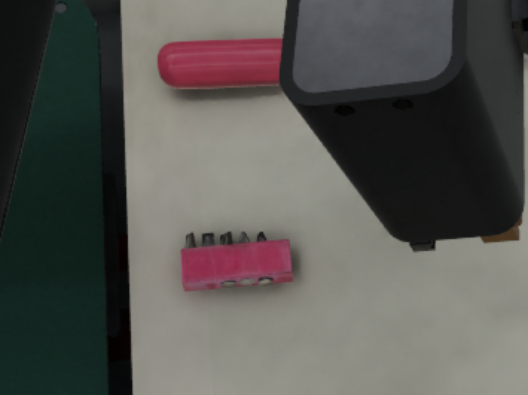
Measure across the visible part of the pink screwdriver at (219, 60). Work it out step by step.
Actual size ~ 2.1 cm
Edges: (219, 40), (221, 87)
Apparent size = sqrt((221 - 219)**2 + (87 - 40)**2) = 47 px
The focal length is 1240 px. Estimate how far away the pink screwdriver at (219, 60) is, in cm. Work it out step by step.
Depth = focal length * actual size / apparent size = 1240 * 2.1 / 47 = 55.4 cm
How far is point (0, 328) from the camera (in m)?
1.022
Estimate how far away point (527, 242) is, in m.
0.553
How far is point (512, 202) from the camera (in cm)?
36.4
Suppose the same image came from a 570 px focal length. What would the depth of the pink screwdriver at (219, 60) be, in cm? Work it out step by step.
Depth = focal length * actual size / apparent size = 570 * 2.1 / 47 = 25.5 cm
